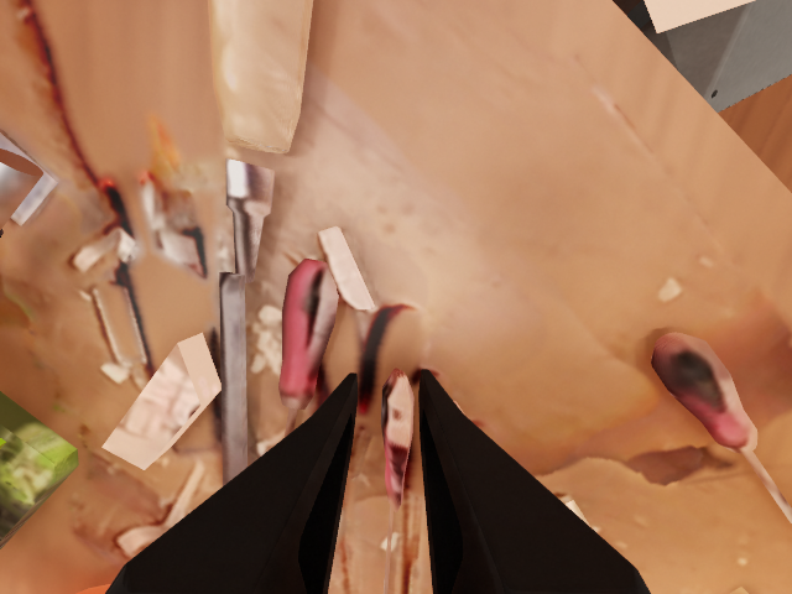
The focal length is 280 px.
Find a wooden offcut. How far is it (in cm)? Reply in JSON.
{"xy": [167, 401], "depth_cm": 10.4}
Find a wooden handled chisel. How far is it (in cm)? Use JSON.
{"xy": [276, 67], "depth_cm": 8.1}
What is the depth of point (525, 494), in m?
0.05
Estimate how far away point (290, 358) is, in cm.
10.8
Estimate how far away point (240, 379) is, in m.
0.11
